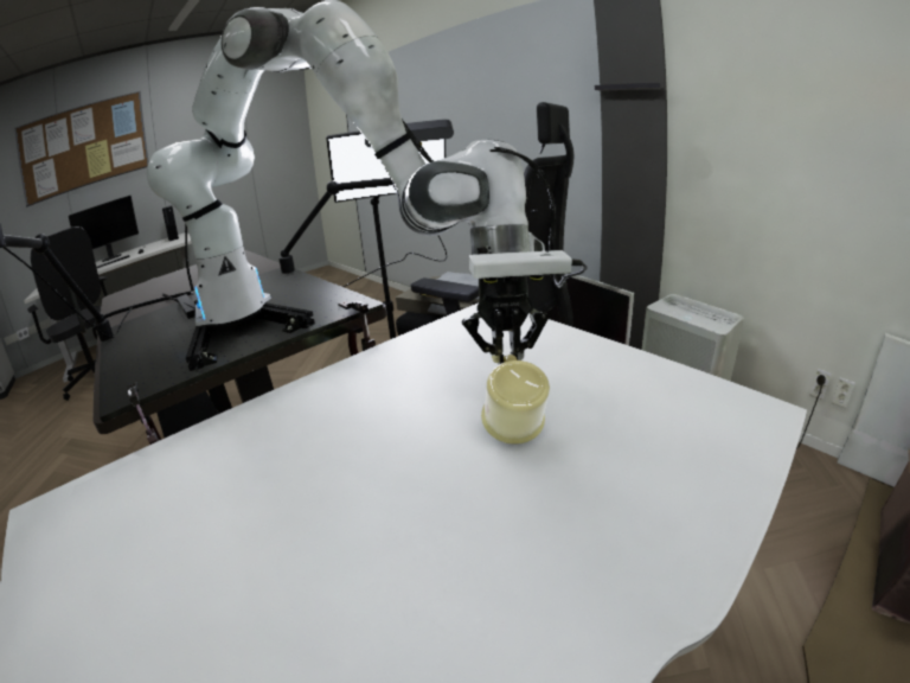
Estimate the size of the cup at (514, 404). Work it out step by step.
Real size: about 12.2 cm
Endpoints: (508, 443), (523, 360)
Size in pixels = sqrt((523 - 508)^2 + (443 - 360)^2) = 84 px
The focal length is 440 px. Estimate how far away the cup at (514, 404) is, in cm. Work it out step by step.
Distance = focal length * real size / size in pixels = 440 * 12.2 / 84 = 63.9 cm
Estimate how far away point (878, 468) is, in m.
1.142
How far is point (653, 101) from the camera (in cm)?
151.5
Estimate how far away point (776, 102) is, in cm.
114.0
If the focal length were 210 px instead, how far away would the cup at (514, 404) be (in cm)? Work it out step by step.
Distance = focal length * real size / size in pixels = 210 * 12.2 / 84 = 30.5 cm
